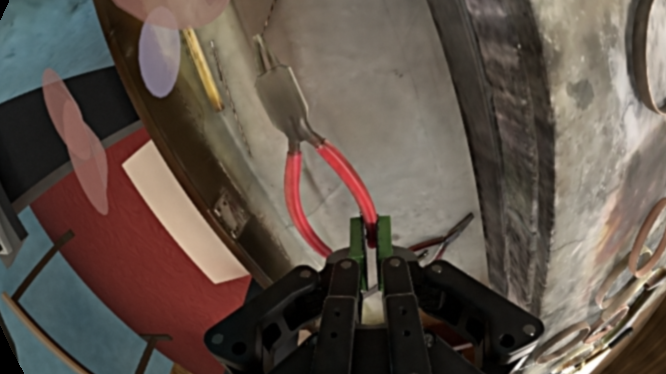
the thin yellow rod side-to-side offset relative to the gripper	left 196 mm
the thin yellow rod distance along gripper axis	137 mm
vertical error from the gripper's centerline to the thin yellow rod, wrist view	up 131 mm
